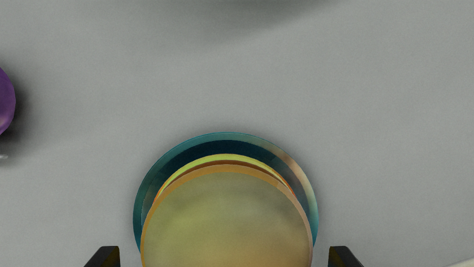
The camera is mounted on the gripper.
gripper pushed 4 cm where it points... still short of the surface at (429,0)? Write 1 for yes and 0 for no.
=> 1
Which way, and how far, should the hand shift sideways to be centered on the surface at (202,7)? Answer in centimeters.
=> 1.3 cm left
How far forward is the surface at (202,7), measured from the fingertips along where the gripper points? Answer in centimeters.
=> 6.3 cm
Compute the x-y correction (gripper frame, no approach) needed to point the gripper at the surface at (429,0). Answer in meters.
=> 0.123 m right and 0.126 m up
